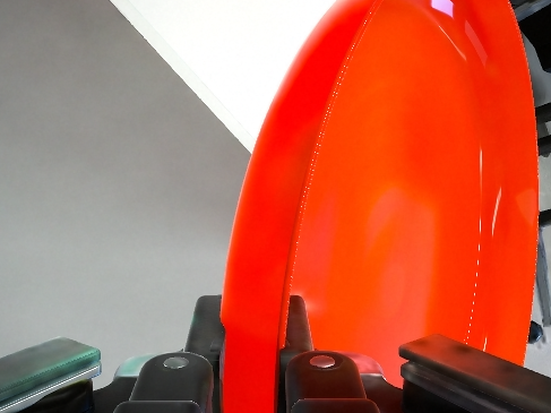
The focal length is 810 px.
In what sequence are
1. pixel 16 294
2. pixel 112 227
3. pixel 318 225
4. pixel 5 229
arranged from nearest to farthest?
pixel 318 225 → pixel 112 227 → pixel 5 229 → pixel 16 294

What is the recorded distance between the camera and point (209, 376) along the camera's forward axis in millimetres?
130

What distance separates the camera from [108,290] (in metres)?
0.466

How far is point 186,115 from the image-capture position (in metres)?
0.344

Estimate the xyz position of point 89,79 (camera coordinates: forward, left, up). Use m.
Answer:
(0.343, 0.078, 0.053)

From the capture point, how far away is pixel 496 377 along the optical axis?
0.387 feet

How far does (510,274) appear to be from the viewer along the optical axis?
0.300 meters

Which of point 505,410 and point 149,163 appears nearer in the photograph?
point 505,410

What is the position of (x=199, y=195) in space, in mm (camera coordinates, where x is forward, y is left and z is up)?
(381, 36, 5)

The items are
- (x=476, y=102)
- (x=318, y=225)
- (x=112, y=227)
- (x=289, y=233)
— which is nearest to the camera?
(x=289, y=233)

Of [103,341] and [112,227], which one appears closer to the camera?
[112,227]

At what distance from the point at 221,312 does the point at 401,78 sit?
9.7 cm

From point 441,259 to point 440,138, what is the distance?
40 mm

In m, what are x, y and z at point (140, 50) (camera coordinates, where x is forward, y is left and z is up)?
(0.324, 0.053, 0.062)

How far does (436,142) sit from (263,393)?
5.06 inches

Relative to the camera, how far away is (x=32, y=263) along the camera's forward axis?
0.465m

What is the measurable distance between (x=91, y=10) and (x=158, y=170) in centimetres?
8.6

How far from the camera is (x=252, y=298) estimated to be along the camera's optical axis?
0.488 feet

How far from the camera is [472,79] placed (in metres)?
0.269

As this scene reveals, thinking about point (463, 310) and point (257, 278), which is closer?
point (257, 278)

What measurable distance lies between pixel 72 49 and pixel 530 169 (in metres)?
0.185

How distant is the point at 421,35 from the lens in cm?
23.5

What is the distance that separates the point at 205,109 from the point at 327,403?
0.793 feet
